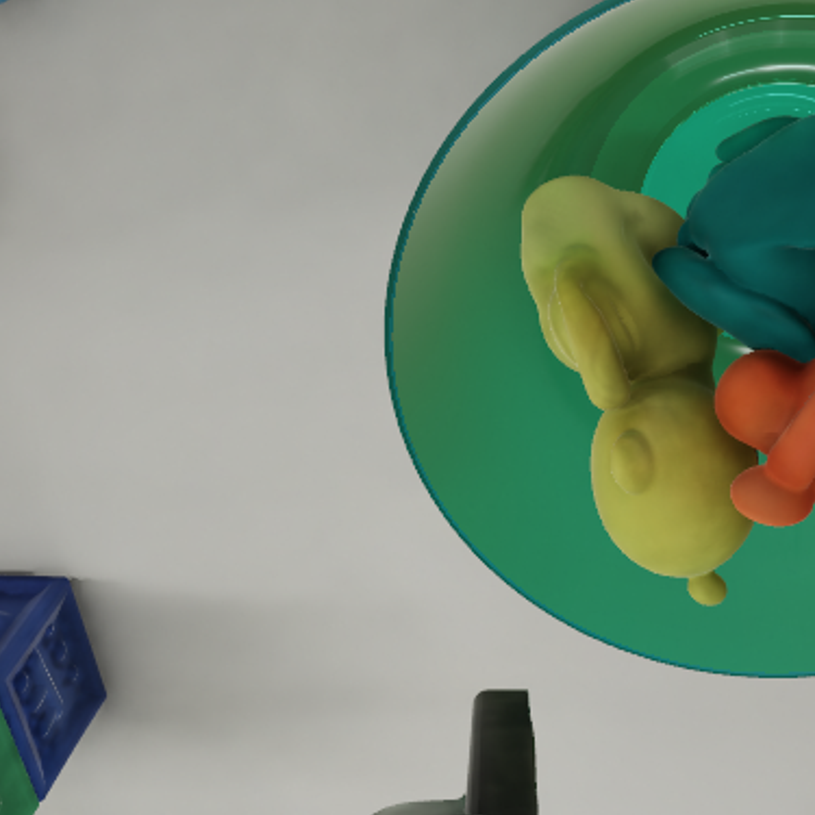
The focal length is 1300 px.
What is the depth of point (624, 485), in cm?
27.4
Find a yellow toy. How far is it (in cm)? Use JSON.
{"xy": [600, 259], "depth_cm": 27.7}
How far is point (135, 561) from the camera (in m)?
0.423
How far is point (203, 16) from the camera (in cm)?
31.2
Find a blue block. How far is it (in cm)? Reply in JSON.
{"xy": [38, 696], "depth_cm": 41.6}
